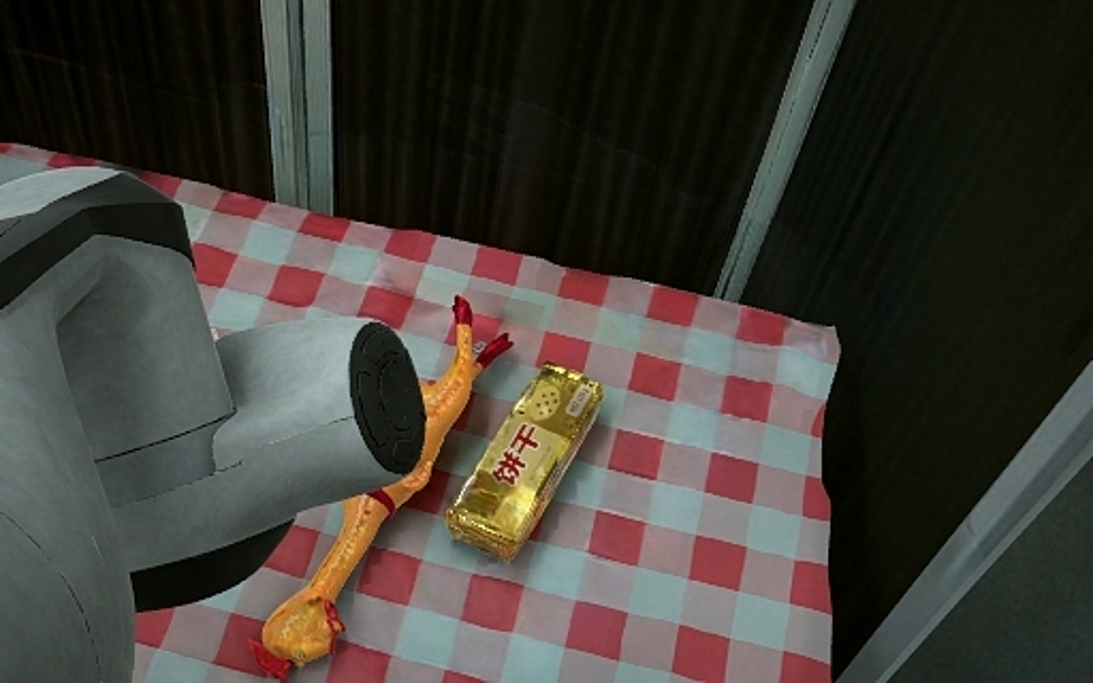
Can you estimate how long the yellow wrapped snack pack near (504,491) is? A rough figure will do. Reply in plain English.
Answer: Around 17 centimeters, longest side.
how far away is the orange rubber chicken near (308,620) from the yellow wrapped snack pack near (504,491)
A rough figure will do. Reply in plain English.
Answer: Straight line: 17 centimeters.
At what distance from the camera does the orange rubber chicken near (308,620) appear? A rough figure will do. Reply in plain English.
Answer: Looks like 94 centimeters.
